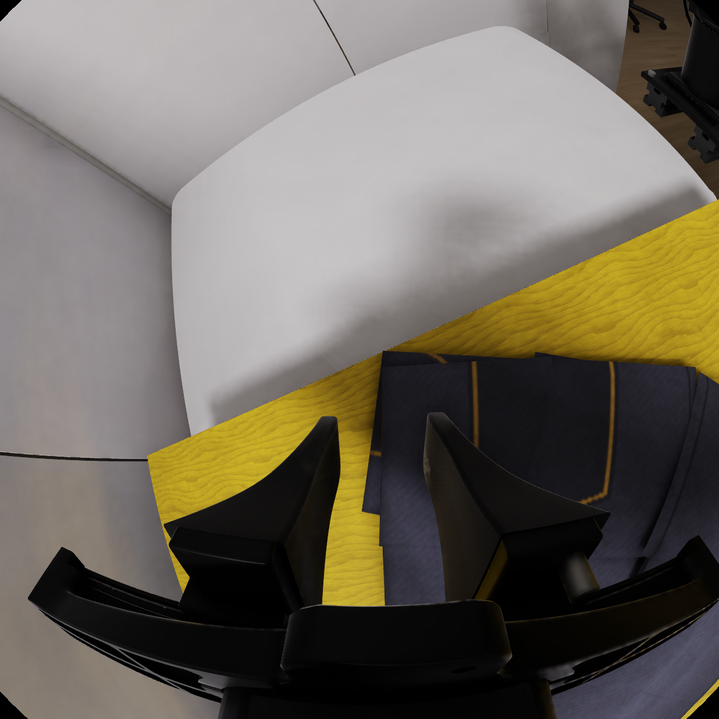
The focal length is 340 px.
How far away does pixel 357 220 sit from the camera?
29.5 cm

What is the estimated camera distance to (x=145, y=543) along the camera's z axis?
0.22 m

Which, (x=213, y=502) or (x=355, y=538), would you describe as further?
(x=213, y=502)

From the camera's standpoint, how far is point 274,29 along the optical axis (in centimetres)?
29.2

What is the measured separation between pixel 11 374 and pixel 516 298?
0.36 m

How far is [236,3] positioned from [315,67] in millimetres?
165

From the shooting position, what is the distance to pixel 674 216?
18.6 cm

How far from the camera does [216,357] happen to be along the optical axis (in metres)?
0.32

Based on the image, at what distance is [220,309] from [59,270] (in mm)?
193

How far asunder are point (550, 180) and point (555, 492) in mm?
259

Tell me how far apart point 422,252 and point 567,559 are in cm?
25.5

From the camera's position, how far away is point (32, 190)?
0.725 feet

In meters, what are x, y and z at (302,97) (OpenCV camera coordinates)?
(-0.090, -0.414, 0.416)

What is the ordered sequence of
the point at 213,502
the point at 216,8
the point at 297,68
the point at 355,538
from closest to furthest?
the point at 355,538 < the point at 213,502 < the point at 216,8 < the point at 297,68

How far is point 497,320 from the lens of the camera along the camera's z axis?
0.494 feet

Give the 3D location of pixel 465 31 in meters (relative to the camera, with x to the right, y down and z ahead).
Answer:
(0.177, -0.545, 0.352)

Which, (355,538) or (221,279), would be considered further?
(221,279)

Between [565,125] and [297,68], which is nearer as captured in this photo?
[565,125]

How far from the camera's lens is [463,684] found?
0.078 ft

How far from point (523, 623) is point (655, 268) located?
0.18 metres

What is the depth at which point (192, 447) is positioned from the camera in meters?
0.20

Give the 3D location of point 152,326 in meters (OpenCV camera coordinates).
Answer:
(-0.253, -0.040, 0.357)

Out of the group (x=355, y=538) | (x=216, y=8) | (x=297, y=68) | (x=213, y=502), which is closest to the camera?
(x=355, y=538)
